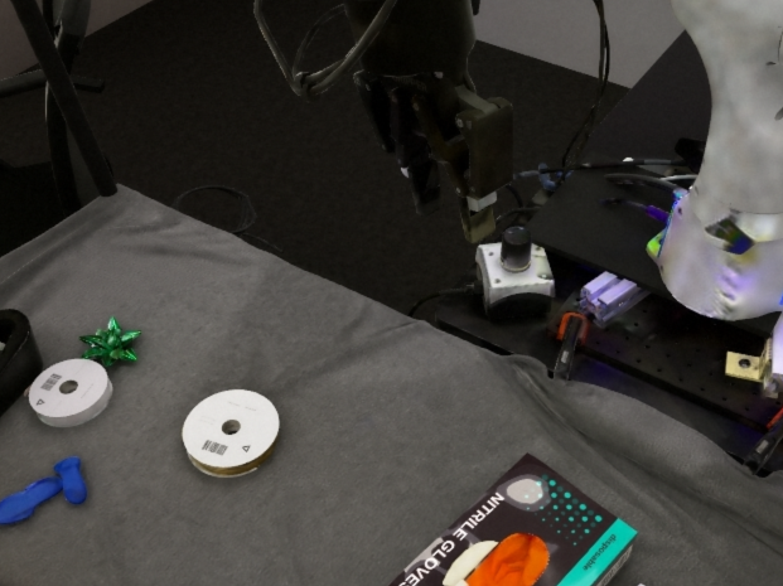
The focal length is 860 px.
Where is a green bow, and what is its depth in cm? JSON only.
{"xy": [110, 353], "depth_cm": 99.2}
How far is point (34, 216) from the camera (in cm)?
157.4
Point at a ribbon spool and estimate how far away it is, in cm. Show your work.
Position in the image: (251, 426)
Endpoints: (186, 449), (278, 416)
Size in the image = √((278 − 186)² + (449 − 416)²) = 98 px
Actual size ≈ 9.8 cm
Distance from the camera = focal length × actual size ÷ size in the image = 860 × 9.8 ÷ 98 = 86.0 cm
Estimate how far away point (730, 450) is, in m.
0.913
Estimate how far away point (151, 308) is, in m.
1.051
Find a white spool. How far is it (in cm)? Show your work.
Position in the image: (48, 391)
Endpoints: (38, 414), (105, 370)
Size in the image = √((105 − 38)² + (414 − 370)²) = 80 px
Actual size ≈ 8.2 cm
Distance from the camera = focal length × actual size ÷ size in the image = 860 × 8.2 ÷ 80 = 88.1 cm
